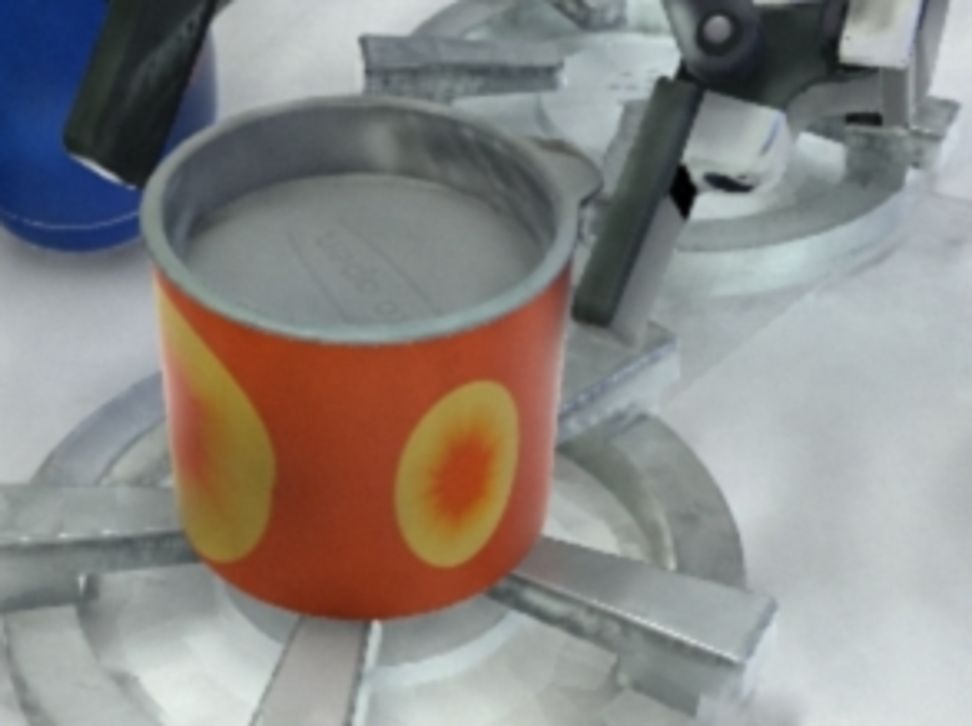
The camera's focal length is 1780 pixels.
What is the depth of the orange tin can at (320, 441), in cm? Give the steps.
Physical span ≈ 6.0 cm
Edges: (169, 445), (553, 435)
Apparent span = √((553 − 169)² + (445 − 435)²) = 384 px
Depth = focal length × physical span / apparent span = 1780 × 6.0 / 384 = 27.8 cm
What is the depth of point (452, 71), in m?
0.408
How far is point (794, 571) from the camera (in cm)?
32.8
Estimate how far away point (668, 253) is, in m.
0.275
